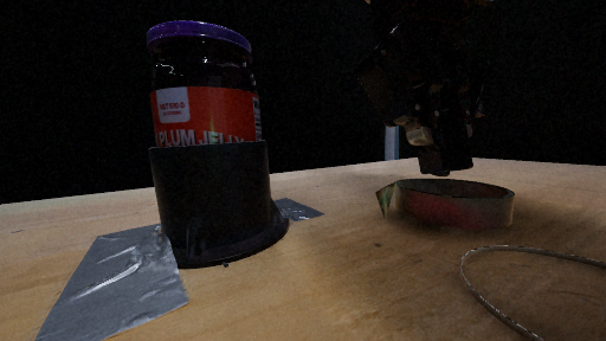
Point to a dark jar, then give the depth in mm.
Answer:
(220, 97), 130 mm

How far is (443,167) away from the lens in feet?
0.555

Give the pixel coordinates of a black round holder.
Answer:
(230, 192)

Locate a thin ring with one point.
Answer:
[472, 291]

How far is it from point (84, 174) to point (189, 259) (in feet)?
1.987

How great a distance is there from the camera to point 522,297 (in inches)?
3.58

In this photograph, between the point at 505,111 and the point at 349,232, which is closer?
the point at 349,232

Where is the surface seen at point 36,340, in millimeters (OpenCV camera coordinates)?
(-98, 63, 81)

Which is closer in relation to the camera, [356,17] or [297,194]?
[297,194]

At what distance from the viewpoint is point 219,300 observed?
97 millimetres

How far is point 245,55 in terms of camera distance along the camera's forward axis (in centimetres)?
15.0

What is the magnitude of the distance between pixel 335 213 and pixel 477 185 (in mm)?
131

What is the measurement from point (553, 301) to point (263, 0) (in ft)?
2.623

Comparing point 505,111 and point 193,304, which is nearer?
point 193,304

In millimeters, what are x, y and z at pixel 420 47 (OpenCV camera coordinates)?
(94, -98, 176)

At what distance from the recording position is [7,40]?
0.439m

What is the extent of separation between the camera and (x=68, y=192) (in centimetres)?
51.5

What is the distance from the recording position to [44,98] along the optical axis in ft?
1.563

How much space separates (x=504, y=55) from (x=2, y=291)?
810 mm

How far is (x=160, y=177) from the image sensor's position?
0.437 feet

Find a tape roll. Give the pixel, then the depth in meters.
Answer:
(483, 200), 0.145 meters
